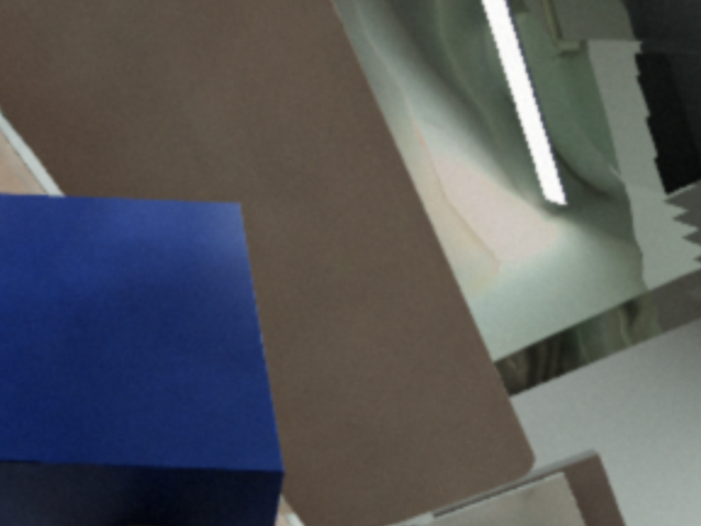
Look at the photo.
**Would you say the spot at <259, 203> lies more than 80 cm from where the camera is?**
No

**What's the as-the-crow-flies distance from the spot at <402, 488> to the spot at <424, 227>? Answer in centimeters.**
37.2 cm

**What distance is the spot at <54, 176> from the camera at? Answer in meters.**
0.531 m

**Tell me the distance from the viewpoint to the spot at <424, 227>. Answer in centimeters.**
63.5 cm

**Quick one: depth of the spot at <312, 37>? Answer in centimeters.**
55.0 cm

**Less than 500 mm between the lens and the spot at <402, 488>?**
No

